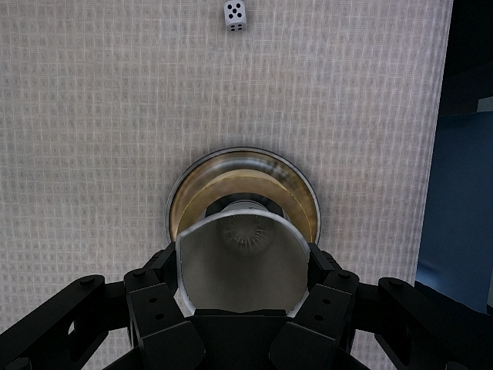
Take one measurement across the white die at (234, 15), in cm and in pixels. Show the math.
True size ~ 1.6 cm
Endpoints: (224, 17), (245, 14)
Apparent size = sqrt((245 - 224)**2 + (17 - 14)**2) = 21 px
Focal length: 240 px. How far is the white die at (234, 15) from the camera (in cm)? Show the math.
Distance from the camera = focal length * true size / apparent size = 240 * 1.6 / 21 = 18.3 cm
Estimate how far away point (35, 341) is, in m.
0.067
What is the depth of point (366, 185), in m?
0.224
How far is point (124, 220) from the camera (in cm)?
22.8
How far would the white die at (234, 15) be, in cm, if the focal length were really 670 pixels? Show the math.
Distance from the camera = focal length * true size / apparent size = 670 * 1.6 / 21 = 51.0 cm
